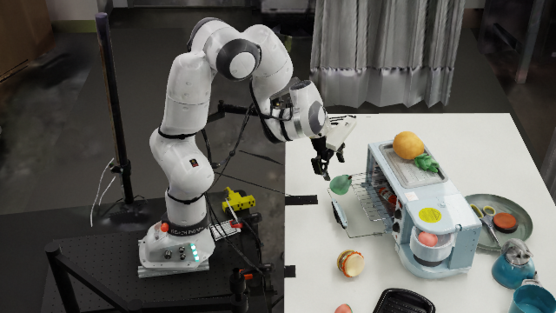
depth check: the round orange disc at (500, 224) vs the light blue toaster oven at (453, 229), which is farther the round orange disc
From this vantage point, how far off is the blue kettle at (516, 274)? 182 cm
What is the Euclidean distance between the light blue toaster oven at (453, 229) and the blue kettle at (516, 274)? 25 cm
what's the real distance the surface at (257, 169) to the round orange disc at (500, 224) 173 cm
